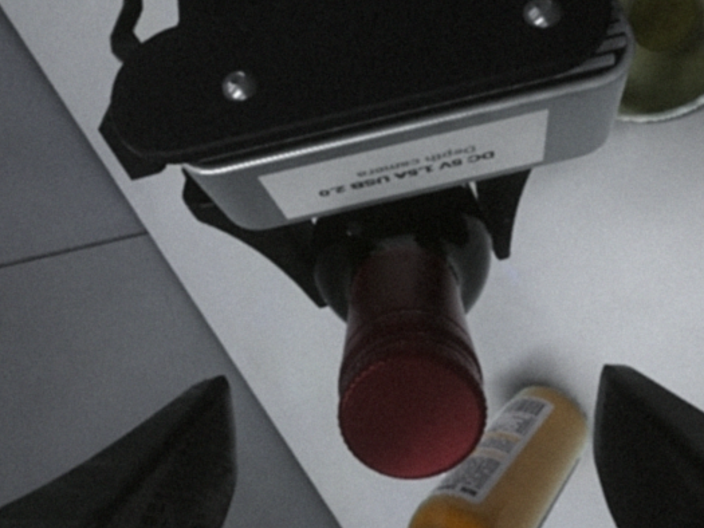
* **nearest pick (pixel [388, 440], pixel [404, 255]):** pixel [388, 440]
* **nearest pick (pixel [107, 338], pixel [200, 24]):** pixel [200, 24]
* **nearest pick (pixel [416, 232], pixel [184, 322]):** pixel [416, 232]
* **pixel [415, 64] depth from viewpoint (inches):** 3.5
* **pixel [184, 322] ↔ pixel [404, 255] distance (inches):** 17.6
